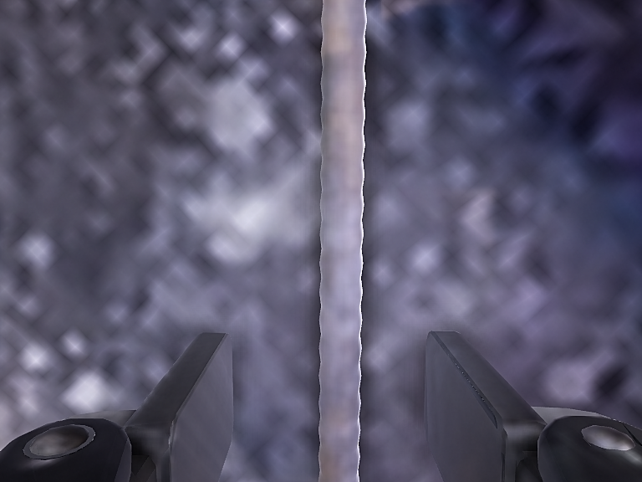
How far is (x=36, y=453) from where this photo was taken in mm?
40

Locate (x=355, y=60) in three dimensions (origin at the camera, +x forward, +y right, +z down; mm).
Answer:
(86, 7, -34)

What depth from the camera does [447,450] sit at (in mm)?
72

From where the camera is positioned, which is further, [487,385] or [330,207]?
[330,207]

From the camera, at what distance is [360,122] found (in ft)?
0.288

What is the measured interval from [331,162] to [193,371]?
0.150 ft

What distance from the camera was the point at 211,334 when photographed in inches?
3.28

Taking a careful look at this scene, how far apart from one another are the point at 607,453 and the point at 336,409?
5.9 centimetres

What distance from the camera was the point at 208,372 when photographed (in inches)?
2.69

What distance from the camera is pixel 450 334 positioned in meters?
0.081

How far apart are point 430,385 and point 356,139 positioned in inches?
1.91

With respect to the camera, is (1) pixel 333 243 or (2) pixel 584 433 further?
(1) pixel 333 243

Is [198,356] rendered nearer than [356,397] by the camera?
Yes

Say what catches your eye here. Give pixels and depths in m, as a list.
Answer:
- rippled rod (343, 339): 0.091 m

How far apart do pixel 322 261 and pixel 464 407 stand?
4.0cm

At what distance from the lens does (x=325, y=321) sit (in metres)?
0.092

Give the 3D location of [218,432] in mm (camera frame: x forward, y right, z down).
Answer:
(75, -17, 32)

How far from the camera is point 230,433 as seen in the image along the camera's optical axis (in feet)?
0.281
